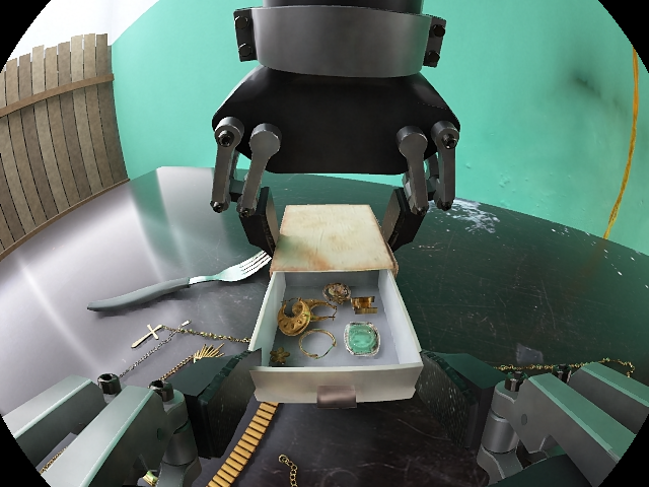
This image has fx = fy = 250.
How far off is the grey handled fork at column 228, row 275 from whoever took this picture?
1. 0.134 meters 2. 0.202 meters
2

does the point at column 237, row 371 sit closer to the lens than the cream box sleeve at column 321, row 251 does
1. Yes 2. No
1

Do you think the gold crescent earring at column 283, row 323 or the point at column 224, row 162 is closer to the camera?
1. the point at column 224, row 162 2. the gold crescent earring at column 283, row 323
1

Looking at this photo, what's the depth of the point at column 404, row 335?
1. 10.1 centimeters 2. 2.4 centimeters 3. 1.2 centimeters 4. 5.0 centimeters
1

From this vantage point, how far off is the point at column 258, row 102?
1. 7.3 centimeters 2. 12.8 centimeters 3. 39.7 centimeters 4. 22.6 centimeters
1

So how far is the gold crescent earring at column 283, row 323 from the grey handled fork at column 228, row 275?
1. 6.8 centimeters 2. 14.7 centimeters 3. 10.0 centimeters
3

